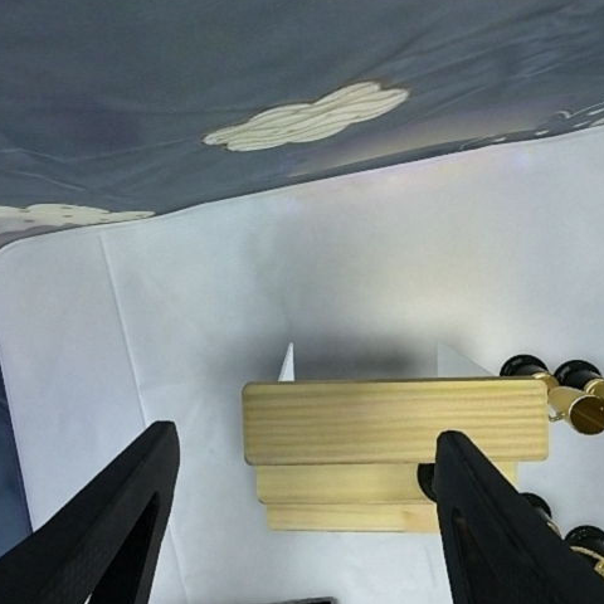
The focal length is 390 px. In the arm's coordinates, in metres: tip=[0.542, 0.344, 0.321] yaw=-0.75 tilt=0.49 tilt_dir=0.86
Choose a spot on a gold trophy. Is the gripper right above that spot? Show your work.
Gold trophy: at (590, 413)
Where the gripper would land: (312, 303)
Gap right in the image: about 0.225 m
Gap up in the image: about -0.071 m
Image right, in the arm's axes = (cos(yaw), sin(yaw)) = (cos(-0.75), sin(-0.75)) = (0.732, -0.682)
Image up, in the arm's axes = (-sin(yaw), cos(yaw)) = (0.682, 0.732)
Move = gap right * image right + gap up * image up = 0.225 * (0.732, -0.682) + (-0.071) * (0.682, 0.732) = (0.116, -0.205) m
Goal = tip + move = (0.542, 0.344) + (0.116, -0.205) = (0.658, 0.139) m
Distance to move = sqrt(0.116^2 + (-0.205)^2) = 0.236 m
Lined up (within 0.02 m)? 0.236 >= 0.02, so no
